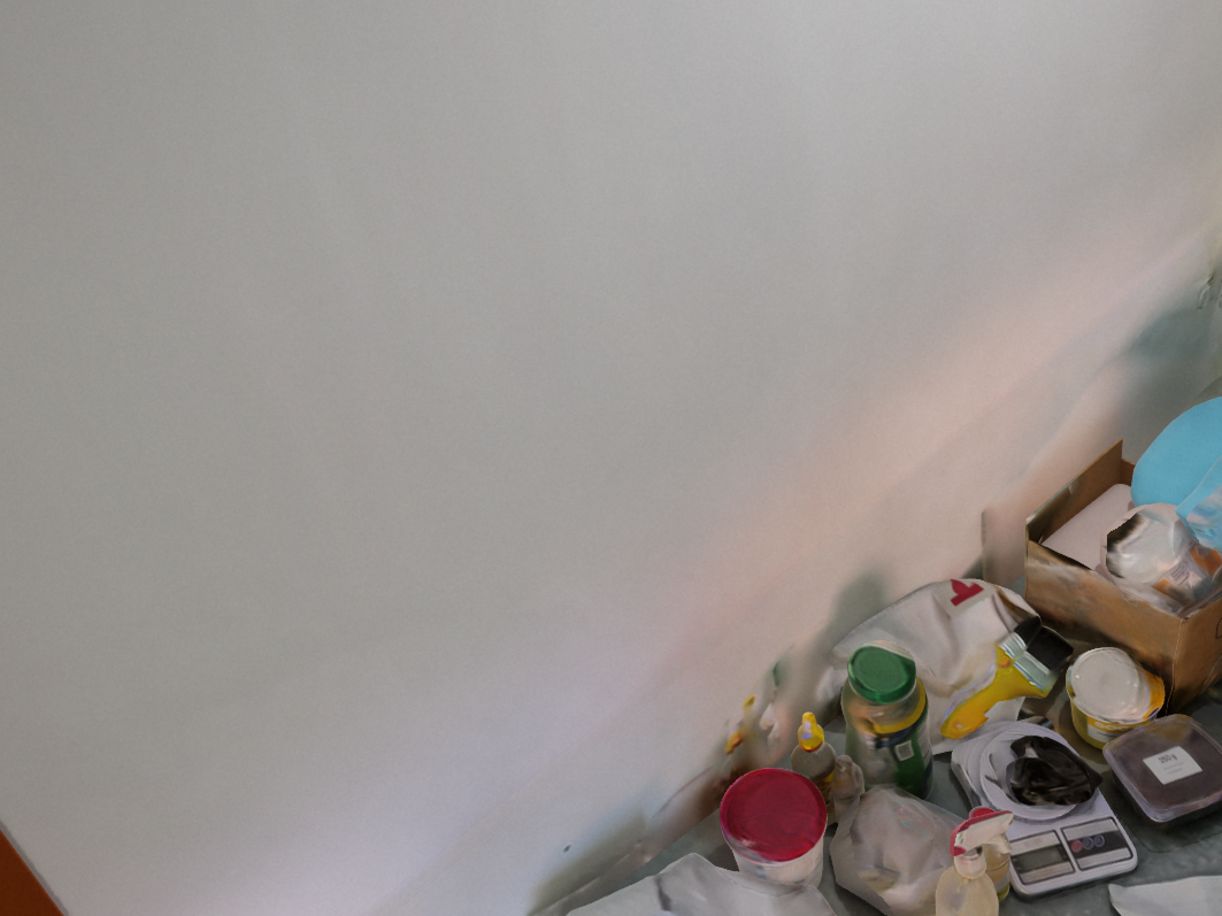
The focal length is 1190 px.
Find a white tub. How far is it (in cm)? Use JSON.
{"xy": [756, 823], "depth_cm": 149.3}
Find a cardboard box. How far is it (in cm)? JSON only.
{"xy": [1174, 647], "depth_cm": 157.8}
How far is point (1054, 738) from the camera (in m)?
1.62
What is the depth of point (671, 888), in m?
1.48
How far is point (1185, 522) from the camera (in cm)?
155.5
